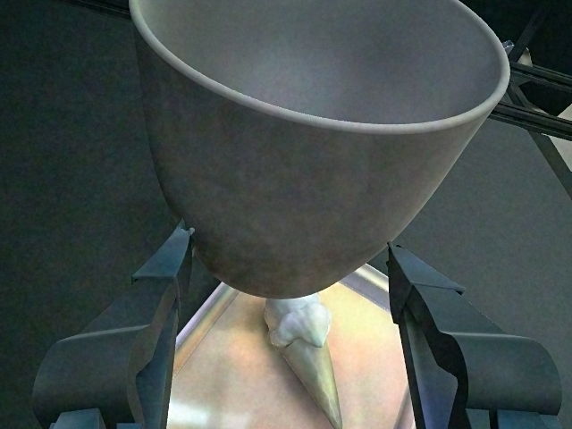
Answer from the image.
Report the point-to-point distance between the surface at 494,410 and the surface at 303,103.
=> about 17.7 cm
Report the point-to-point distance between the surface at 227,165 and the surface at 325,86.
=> about 11.8 cm
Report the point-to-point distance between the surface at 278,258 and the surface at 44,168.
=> about 27.4 cm
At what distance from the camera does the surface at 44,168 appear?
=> about 37.5 cm
